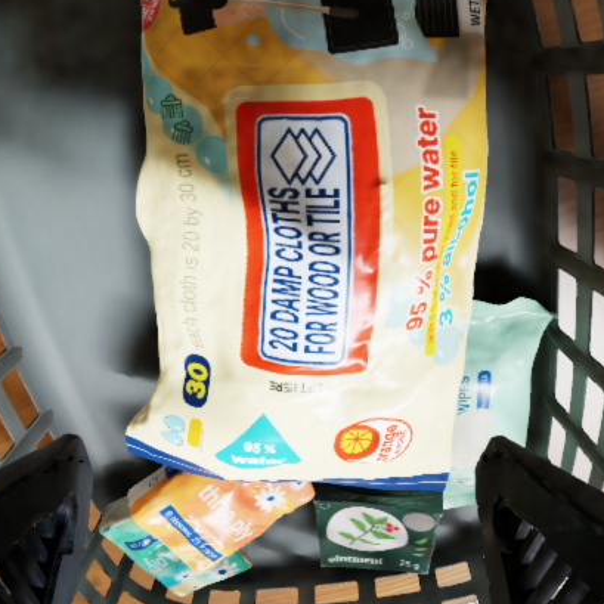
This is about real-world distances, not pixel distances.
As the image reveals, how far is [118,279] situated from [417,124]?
0.444 feet

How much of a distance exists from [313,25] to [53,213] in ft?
0.429

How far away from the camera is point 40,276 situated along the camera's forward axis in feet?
0.637

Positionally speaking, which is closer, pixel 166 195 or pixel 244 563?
pixel 166 195

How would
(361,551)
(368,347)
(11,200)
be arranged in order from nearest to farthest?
(368,347), (11,200), (361,551)

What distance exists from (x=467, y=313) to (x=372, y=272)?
42mm

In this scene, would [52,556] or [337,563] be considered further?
[337,563]

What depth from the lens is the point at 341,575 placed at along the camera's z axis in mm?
253

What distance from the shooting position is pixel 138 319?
20.2 cm

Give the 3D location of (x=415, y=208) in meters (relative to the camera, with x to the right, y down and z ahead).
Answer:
(0.032, -0.026, 0.132)

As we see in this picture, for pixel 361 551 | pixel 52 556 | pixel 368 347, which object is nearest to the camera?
pixel 52 556

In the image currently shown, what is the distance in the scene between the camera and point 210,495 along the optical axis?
0.630 feet

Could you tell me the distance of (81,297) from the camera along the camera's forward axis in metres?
0.198

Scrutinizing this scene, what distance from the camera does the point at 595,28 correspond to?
168mm

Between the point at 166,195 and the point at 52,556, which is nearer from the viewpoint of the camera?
the point at 52,556

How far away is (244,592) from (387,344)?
0.661 feet

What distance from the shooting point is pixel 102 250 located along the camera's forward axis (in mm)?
189

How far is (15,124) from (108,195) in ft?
0.175

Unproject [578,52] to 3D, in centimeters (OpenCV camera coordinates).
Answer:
(8.4, -7.4, 11.5)

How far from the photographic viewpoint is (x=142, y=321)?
0.662ft

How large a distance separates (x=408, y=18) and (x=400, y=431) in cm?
13.3

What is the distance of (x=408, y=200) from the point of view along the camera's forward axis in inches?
5.17

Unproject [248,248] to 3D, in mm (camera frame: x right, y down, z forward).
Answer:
(-17, -17, 148)
